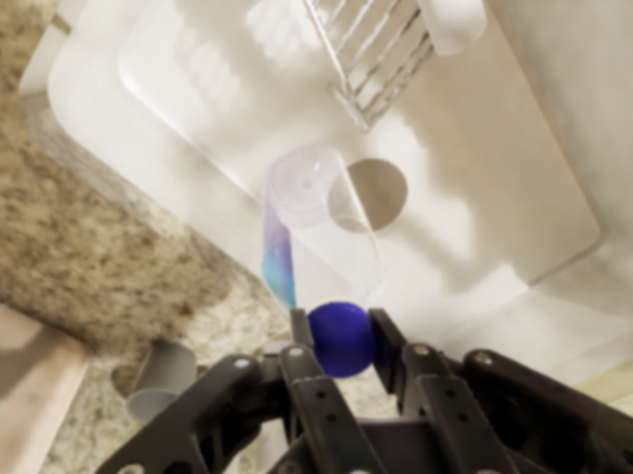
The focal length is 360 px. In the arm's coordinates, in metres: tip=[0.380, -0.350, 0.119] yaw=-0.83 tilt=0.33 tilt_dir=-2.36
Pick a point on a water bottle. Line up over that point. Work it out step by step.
Water bottle: at (309, 232)
Going straight down, the gripper lands at: (304, 191)
Offset right in the image ~ -0.011 m
Offset up in the image ~ 0.032 m, after correcting for the viewing angle (in raw pixels, the point is below the landing spot)
Image right, in the arm's axes = (cos(yaw), sin(yaw)) = (cos(-0.83), sin(-0.83)) = (0.675, -0.738)
Image up, in the arm's axes = (-sin(yaw), cos(yaw)) = (0.738, 0.675)
Move = offset right * image right + offset up * image up = -0.011 * (0.675, -0.738) + 0.032 * (0.738, 0.675) = (0.016, 0.030) m
New position = tip + move = (0.380, -0.350) + (0.016, 0.030) = (0.396, -0.320) m
Distance to move = sqrt(0.016**2 + 0.030**2) = 0.034 m
Lined up before the move (within 0.02 m)? 0.034 >= 0.02, so no
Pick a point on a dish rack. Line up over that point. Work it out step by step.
Dish rack: at (307, 2)
Going straight down, the gripper lands at: (304, 191)
Offset right in the image ~ -0.004 m
Offset up in the image ~ 0.120 m
Image right, in the arm's axes = (cos(yaw), sin(yaw)) = (cos(-0.83), sin(-0.83)) = (0.675, -0.738)
Image up, in the arm's axes = (-sin(yaw), cos(yaw)) = (0.738, 0.675)
Move = offset right * image right + offset up * image up = -0.004 * (0.675, -0.738) + 0.120 * (0.738, 0.675) = (0.086, 0.084) m
New position = tip + move = (0.380, -0.350) + (0.086, 0.084) = (0.466, -0.266) m
Distance to move = sqrt(0.086**2 + 0.084**2) = 0.120 m
Lined up before the move (within 0.02 m)? 0.120 >= 0.02, so no
